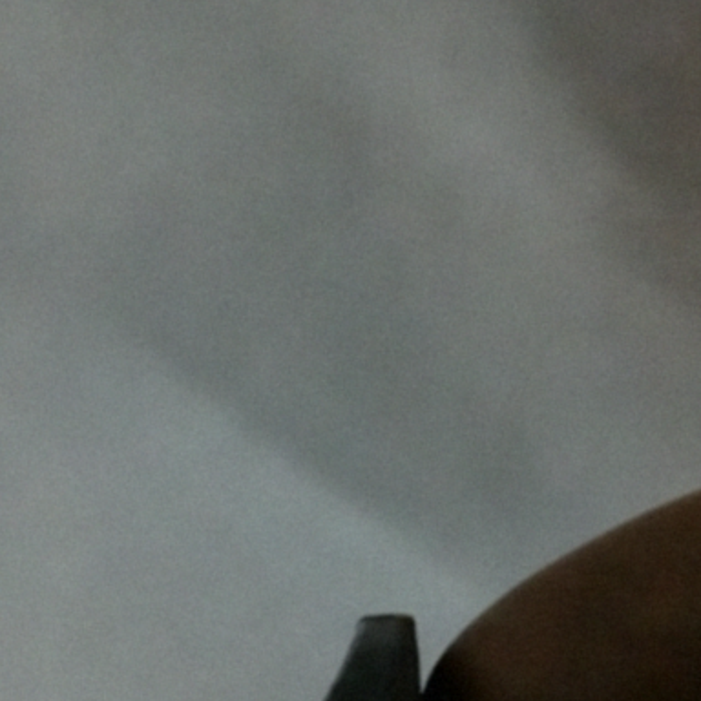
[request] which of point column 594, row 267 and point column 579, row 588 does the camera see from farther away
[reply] It's point column 594, row 267.
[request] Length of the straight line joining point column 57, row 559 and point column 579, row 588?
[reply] Best guess: 173 mm.
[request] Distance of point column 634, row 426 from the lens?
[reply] The camera is 215 mm from point column 634, row 426.
